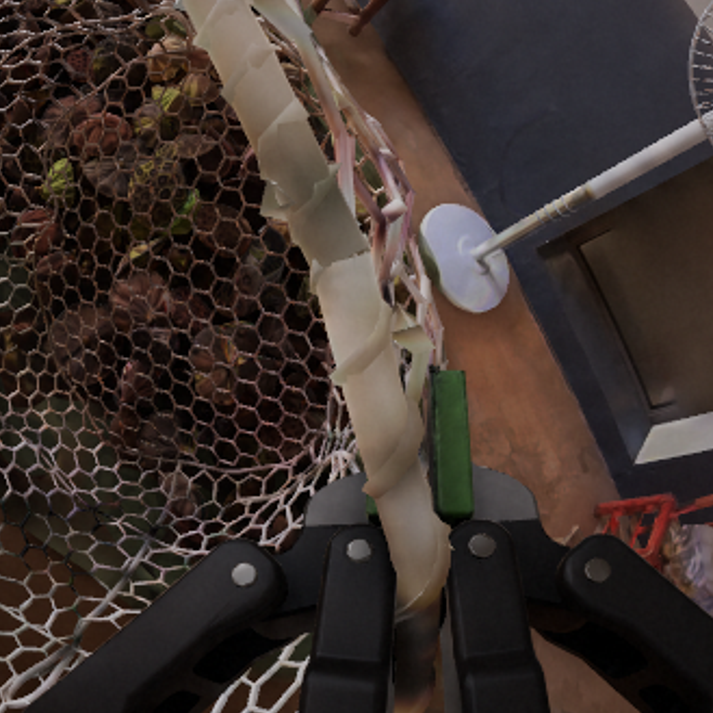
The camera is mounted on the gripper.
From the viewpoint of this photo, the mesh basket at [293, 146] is 0.05 m away.
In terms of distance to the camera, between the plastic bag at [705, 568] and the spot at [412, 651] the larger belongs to the plastic bag at [705, 568].
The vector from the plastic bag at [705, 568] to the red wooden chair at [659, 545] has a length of 0.18 m.
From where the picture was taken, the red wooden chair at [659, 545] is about 1.11 m away.
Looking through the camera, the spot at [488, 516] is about 0.08 m away.
